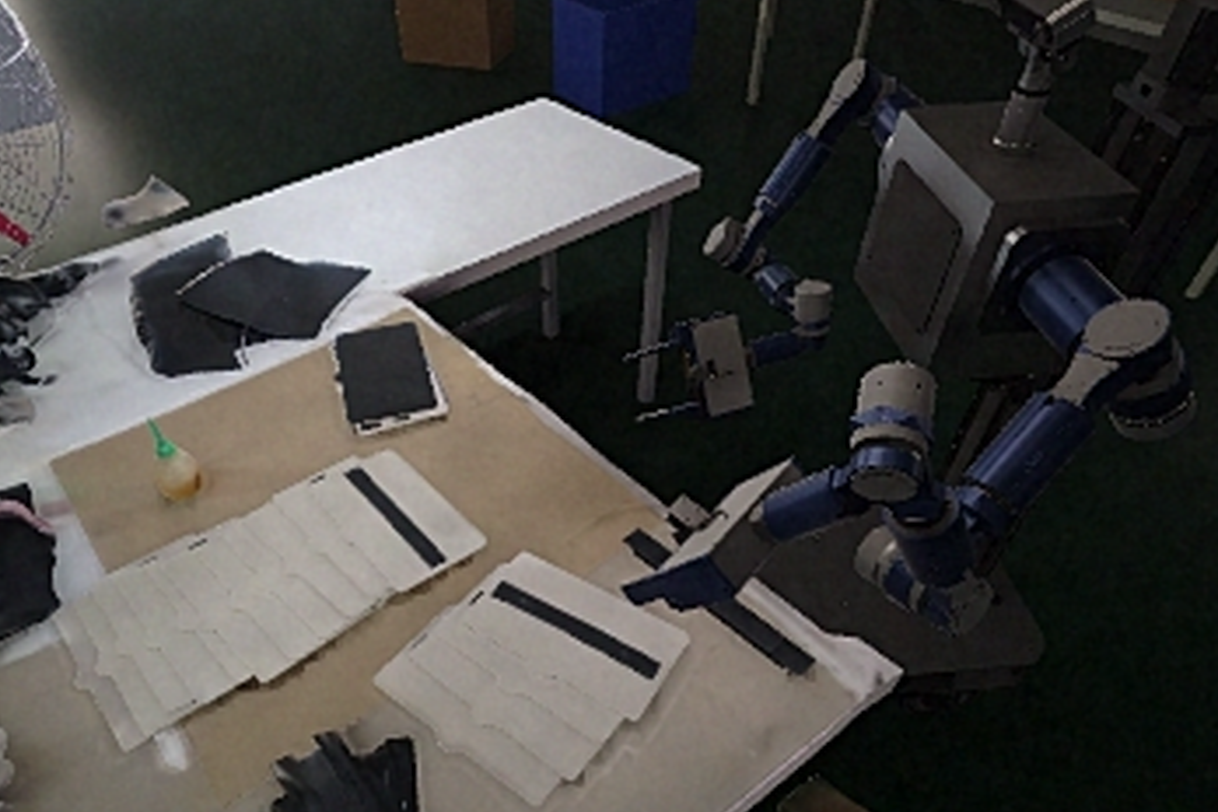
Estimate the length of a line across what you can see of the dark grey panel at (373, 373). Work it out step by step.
Real size ≈ 16.8 cm
Edges: (336, 381), (426, 363)
Apparent size = √((426 − 336)² + (381 − 363)²) = 92 px
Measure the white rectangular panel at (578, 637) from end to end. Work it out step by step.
Real size ≈ 27.7 cm
Edges: (486, 591), (664, 680)
Apparent size = √((664 − 486)² + (680 − 591)²) = 199 px
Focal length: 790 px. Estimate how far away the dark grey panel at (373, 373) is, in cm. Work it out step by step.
Depth = focal length × real size / apparent size = 790 × 16.8 / 92 = 144.3 cm
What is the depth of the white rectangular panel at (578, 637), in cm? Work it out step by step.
Depth = focal length × real size / apparent size = 790 × 27.7 / 199 = 110.0 cm
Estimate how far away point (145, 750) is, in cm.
99.1
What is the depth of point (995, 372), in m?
1.117
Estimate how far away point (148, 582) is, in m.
1.154
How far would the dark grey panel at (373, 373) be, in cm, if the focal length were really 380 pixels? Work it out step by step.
Depth = focal length × real size / apparent size = 380 × 16.8 / 92 = 69.4 cm
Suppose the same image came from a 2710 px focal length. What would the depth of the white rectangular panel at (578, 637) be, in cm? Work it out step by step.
Depth = focal length × real size / apparent size = 2710 × 27.7 / 199 = 377.2 cm
